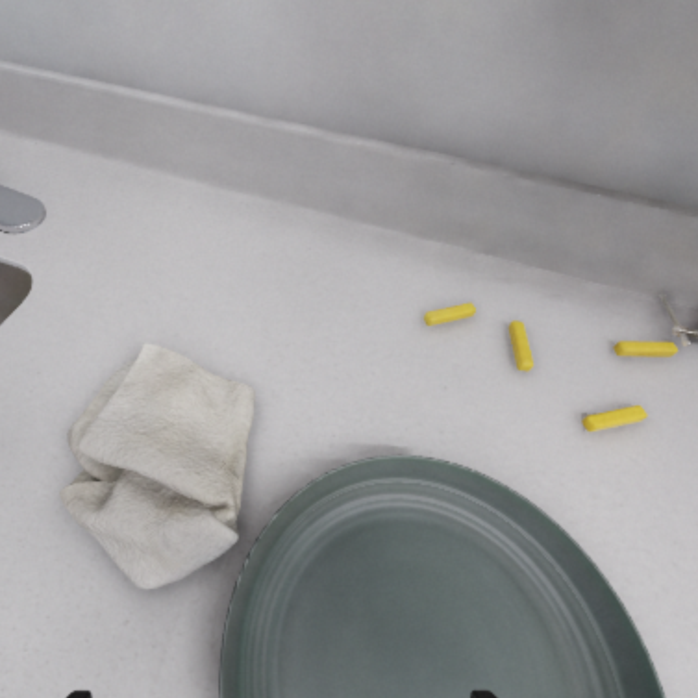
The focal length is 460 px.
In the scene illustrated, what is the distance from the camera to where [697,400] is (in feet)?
1.552

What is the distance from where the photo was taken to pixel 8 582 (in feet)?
0.958

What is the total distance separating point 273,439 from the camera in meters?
0.383

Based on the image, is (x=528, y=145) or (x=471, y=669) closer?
(x=471, y=669)

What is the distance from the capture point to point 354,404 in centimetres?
41.5

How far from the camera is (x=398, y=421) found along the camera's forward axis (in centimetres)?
41.2

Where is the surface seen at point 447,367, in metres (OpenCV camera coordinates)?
(0.084, 0.014, 0.452)

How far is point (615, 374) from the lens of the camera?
0.477m

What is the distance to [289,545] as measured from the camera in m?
0.329

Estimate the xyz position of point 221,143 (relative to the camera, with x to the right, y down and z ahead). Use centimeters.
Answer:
(-15.4, -24.4, 50.9)

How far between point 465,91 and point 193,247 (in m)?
0.313

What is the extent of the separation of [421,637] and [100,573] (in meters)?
0.219

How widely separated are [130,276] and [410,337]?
0.299 metres

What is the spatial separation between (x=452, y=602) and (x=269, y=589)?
0.404 feet

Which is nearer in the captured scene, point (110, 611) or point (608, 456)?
point (110, 611)

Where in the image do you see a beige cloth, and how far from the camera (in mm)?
[182,439], 337 mm

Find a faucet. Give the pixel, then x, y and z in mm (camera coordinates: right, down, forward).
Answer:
(10, 213), at (-397, -159, 467)

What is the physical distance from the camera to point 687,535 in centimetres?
39.8

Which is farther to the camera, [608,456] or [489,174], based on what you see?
[489,174]
